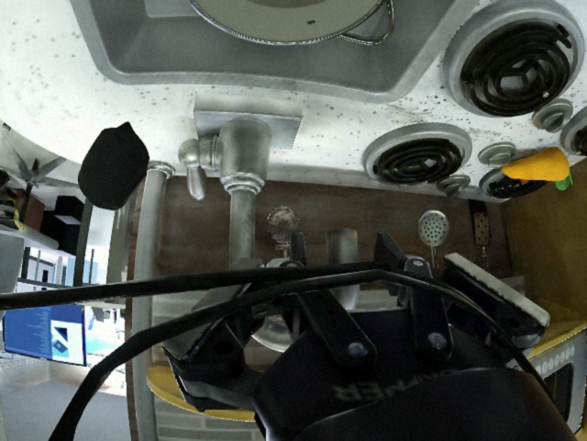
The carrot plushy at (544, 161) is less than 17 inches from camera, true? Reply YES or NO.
YES
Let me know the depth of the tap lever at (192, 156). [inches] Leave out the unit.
8.7
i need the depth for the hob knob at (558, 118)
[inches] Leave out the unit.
7.7
